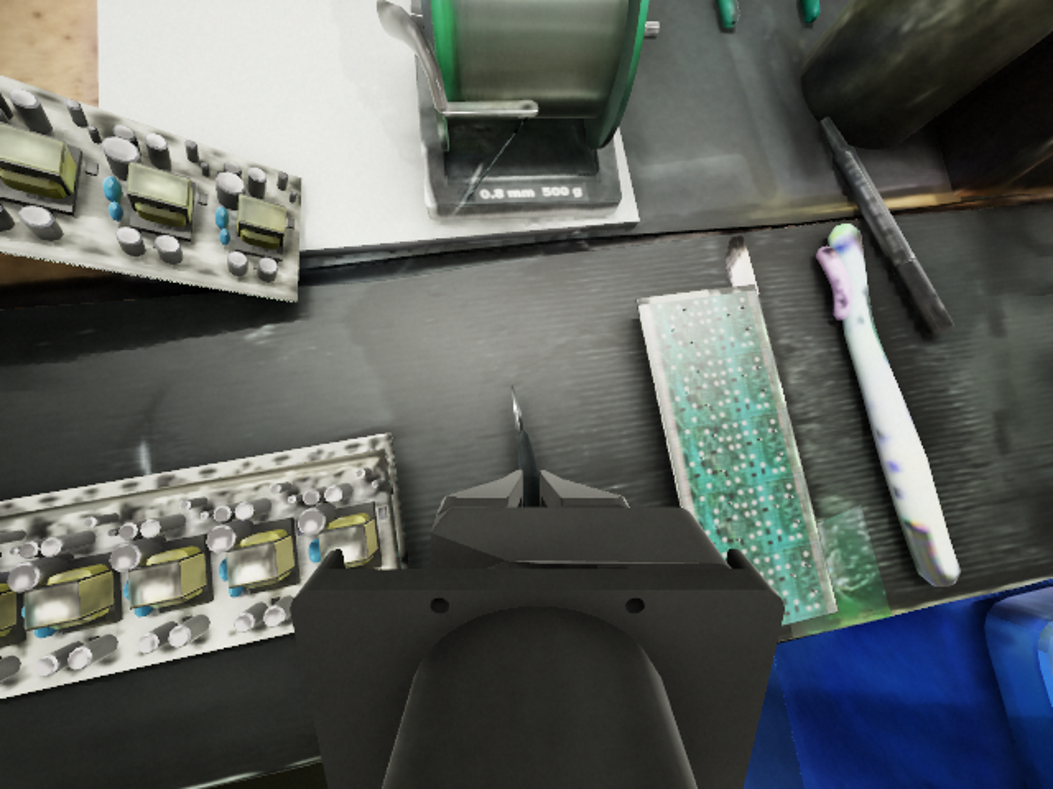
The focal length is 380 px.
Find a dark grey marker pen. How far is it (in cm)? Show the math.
Position in the image: (872, 212)
Endpoints: (822, 119), (903, 262)
Size in pixels = sqrt((903 - 822)^2 + (262 - 119)^2) = 164 px
Real size: about 10.5 cm
Depth = focal length * real size / size in pixels = 380 * 10.5 / 164 = 24.3 cm
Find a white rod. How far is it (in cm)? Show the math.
Position in the image: (920, 531)
Endpoints: (833, 228), (939, 586)
Size in pixels = sqrt((939 - 833)^2 + (586 - 228)^2) = 373 px
Real size: about 20.6 cm
Depth = focal length * real size / size in pixels = 380 * 20.6 / 373 = 21.0 cm
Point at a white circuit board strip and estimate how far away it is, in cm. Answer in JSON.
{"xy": [107, 216], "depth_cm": 15.2}
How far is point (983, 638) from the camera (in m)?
0.312
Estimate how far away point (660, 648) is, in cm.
8.1
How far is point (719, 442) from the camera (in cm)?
19.4
